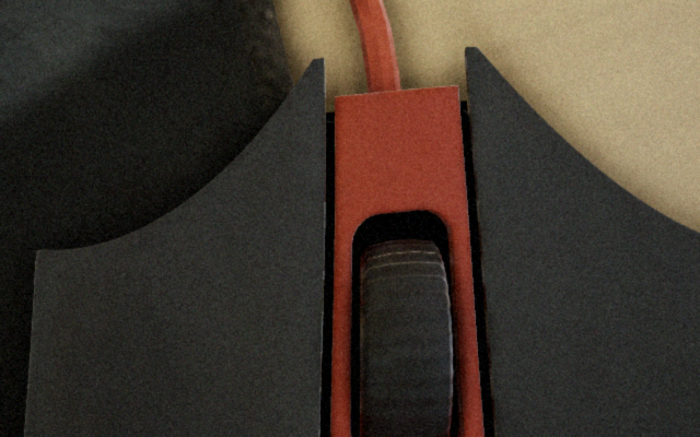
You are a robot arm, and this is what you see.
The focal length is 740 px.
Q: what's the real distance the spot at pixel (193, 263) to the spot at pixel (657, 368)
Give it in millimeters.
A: 40 mm
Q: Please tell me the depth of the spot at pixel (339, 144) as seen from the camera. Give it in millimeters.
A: 66 mm
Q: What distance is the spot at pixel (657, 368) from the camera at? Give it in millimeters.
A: 61 mm
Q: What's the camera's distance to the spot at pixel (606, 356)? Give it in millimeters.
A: 60 mm
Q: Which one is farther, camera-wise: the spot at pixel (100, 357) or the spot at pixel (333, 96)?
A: the spot at pixel (333, 96)
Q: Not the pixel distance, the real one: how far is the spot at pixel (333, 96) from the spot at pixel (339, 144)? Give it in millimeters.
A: 26 mm
